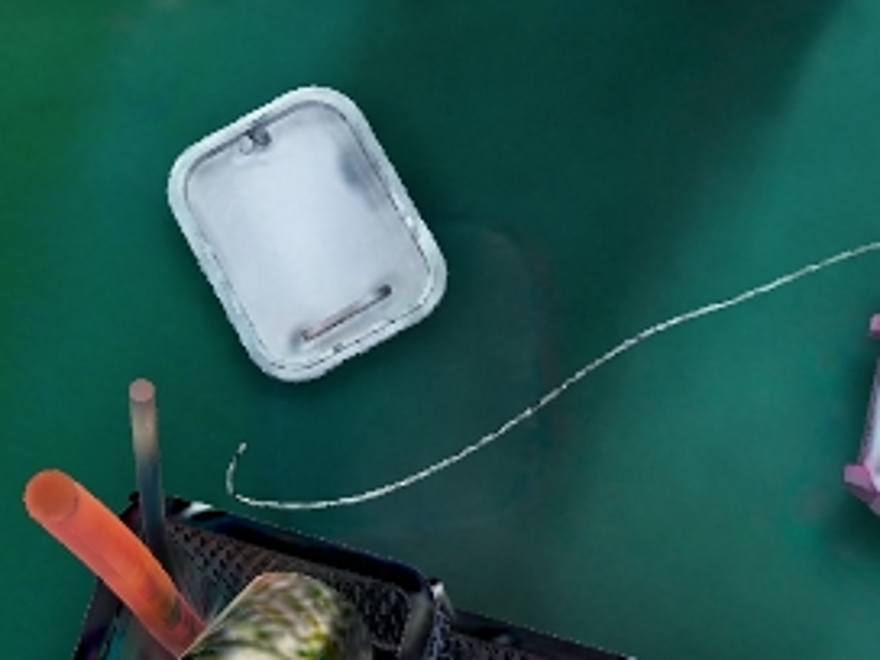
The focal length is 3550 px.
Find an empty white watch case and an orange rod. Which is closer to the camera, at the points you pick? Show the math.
Empty white watch case: at (325, 205), depth: about 58.7 cm
Orange rod: at (59, 496), depth: about 43.5 cm
Depths: 43.5 < 58.7
Closer: orange rod
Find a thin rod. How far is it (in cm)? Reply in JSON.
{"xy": [150, 425], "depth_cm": 45.2}
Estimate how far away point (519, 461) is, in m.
0.58
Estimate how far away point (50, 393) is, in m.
0.59
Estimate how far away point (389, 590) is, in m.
0.49
